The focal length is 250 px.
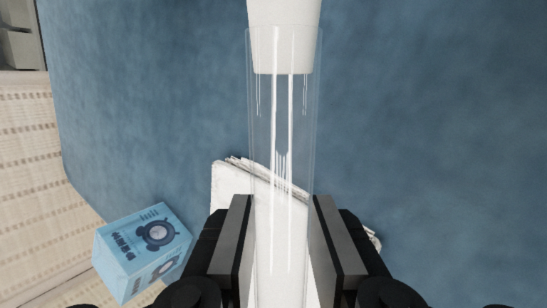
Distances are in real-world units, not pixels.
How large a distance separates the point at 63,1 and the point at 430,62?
499 mm

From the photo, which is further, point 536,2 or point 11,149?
point 11,149

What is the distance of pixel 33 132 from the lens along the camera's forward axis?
52.4cm

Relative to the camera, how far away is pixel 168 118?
28.9 centimetres

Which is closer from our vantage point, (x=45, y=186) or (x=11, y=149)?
(x=11, y=149)

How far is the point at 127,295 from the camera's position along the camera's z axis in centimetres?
27.9

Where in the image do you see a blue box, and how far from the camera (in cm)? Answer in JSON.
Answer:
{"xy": [121, 257], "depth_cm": 26.5}

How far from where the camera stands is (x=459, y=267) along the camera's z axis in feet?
0.496

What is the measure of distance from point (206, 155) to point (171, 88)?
0.280 feet

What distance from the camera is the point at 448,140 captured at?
0.139 meters

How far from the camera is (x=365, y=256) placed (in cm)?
6.1

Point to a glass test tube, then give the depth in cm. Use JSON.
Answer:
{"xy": [274, 78], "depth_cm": 5.8}

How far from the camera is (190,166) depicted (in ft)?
0.941

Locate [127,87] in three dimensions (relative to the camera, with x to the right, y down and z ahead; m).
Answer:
(-0.193, -0.088, 0.326)

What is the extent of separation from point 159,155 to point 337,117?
24.4 cm

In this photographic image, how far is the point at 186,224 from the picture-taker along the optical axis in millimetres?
324

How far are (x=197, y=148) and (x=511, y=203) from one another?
254 millimetres

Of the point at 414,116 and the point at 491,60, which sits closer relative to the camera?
the point at 491,60

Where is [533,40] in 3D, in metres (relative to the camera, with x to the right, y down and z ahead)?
(0.118, -0.051, 0.112)
